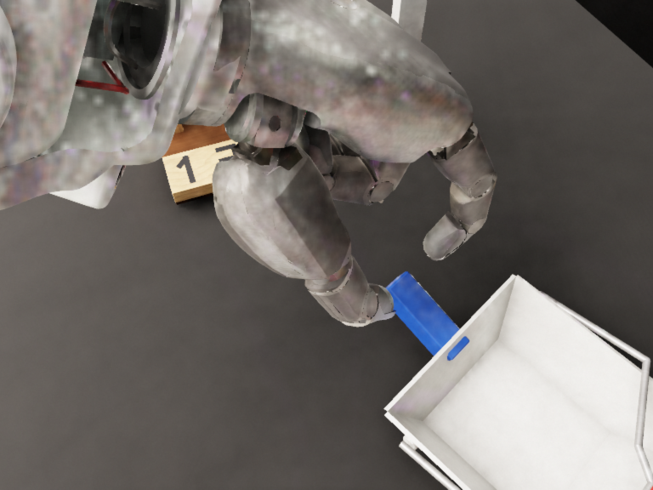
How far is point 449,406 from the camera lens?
1.145 ft

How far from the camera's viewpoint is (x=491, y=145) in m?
0.446

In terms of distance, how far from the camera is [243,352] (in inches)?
14.54

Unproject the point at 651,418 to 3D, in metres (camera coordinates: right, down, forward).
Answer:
(0.164, 0.088, 0.323)

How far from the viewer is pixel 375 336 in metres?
0.374

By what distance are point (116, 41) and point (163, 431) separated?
0.213 m

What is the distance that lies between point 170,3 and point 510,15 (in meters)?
0.396

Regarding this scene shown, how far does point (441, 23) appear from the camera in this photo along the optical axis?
51.0 cm

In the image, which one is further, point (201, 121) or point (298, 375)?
point (298, 375)

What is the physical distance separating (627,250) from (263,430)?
0.814 ft

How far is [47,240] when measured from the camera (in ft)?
1.338

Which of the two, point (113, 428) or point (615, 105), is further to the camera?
point (615, 105)

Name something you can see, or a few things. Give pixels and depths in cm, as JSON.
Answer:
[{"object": "scoop", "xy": [536, 356], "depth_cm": 35.7}]

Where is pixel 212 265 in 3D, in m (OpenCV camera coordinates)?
(-0.069, 0.013, 0.398)

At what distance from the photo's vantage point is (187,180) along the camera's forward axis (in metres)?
0.407

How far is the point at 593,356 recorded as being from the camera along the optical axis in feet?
1.101

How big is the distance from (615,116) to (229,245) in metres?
0.288

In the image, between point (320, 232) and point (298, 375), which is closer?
point (320, 232)
